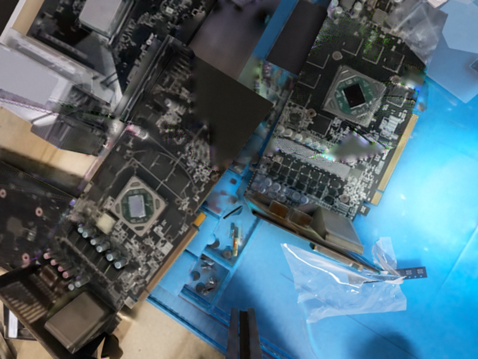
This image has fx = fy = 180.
sideways alignment to the point at [112, 279] (inches; use signs: + is right): -4.4
the clear plastic bag at [323, 283] offset from the jaw tips along pointing direction (inches): 1.9
the black graphics card at [181, 164] horizontal side vs hand: left
move to the circuit board at [355, 69] in tool frame (inches; use signs: + is right and up and forward): (3.8, 6.5, 3.4)
